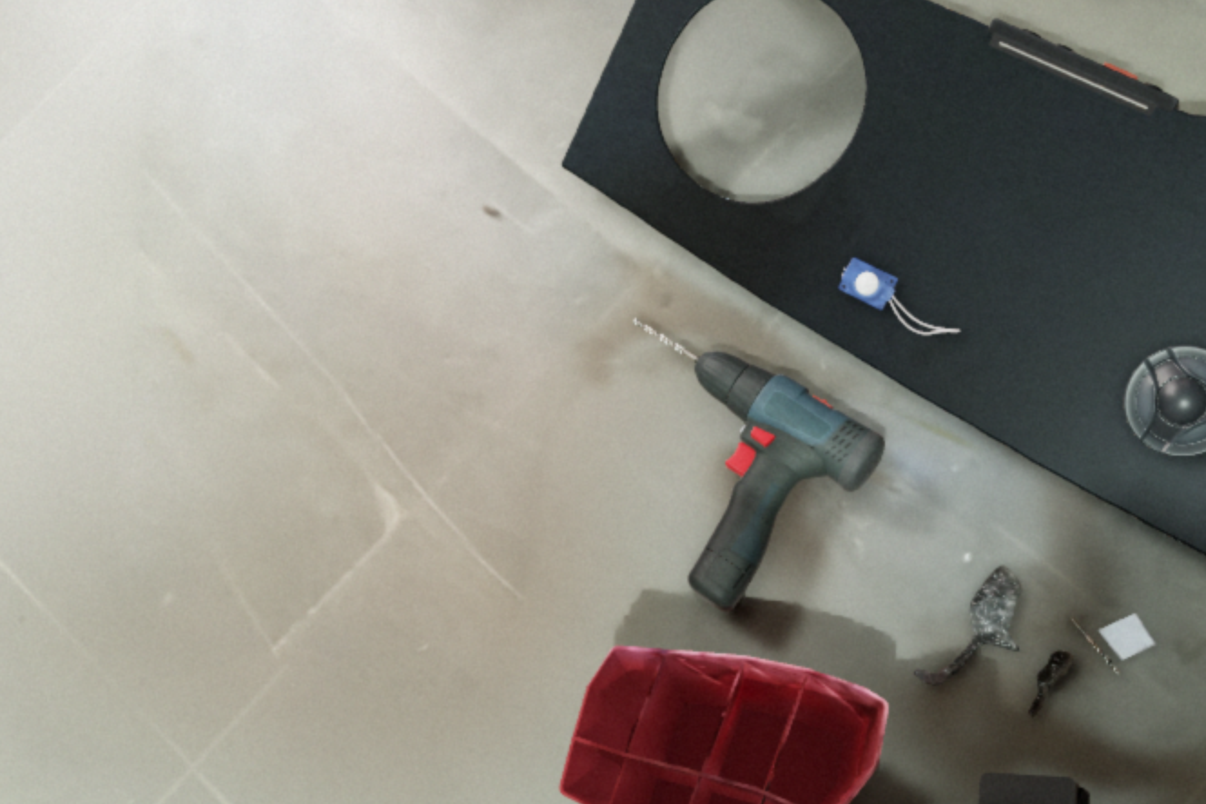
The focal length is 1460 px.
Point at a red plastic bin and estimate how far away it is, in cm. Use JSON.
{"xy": [704, 735], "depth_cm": 116.1}
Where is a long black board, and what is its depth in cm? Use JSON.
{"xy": [1168, 233], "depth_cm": 111.8}
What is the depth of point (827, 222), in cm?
121.7
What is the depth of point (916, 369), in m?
1.200
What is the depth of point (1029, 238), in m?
1.157
